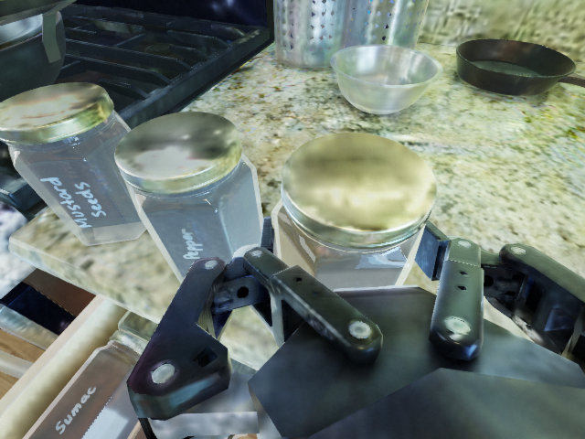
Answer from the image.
### What's nearer the camera in this picture, the grate seen at 149,110 or the small bowl seen at 378,76?
The grate seen at 149,110 and the small bowl seen at 378,76 differ in depth, and the closer of them is the grate.

### Tell me the distance between the spot at 419,274 and the grate seen at 149,110.
The vector from the spot at 419,274 to the grate seen at 149,110 has a length of 13.4 inches.

### Are the camera and the spot at 435,271 separated by more than 2.4 inches? Write 1 for yes and 0 for no.
1

### Let me know whether the spot at 525,149 is farther from the camera than 8.1 inches. Write 1 for yes and 0 for no.
1

### Which of the spot at 516,123 or the small black skillet seen at 494,69 is the shorter distance from the camera?
In this photo, of the spot at 516,123 and the small black skillet seen at 494,69, the one closer to the camera is the spot at 516,123.

